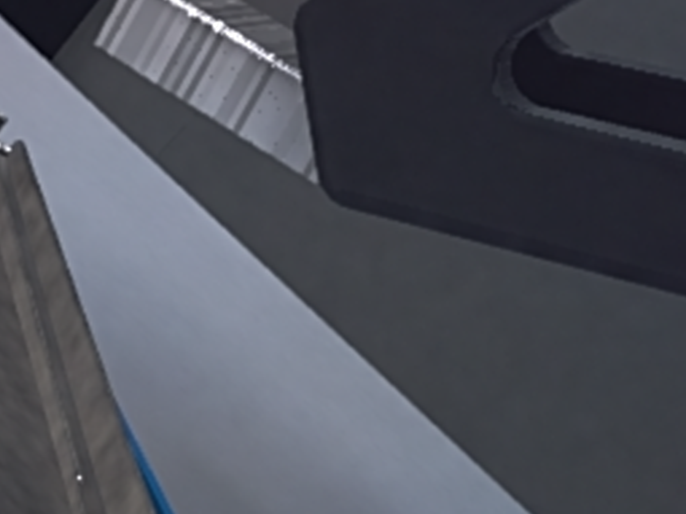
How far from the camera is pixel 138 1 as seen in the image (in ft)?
1.379

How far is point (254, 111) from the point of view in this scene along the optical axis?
418 millimetres

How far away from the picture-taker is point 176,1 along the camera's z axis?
420 millimetres

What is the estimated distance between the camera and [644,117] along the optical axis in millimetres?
424

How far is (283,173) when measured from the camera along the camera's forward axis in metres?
0.688

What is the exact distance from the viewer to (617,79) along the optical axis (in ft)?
1.392

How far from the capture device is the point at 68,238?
531 mm

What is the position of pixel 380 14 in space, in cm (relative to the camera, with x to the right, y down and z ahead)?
(0.3, -1.7, 41.1)

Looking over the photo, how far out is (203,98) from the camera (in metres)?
0.419

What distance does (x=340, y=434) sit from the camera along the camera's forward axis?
21.20 inches
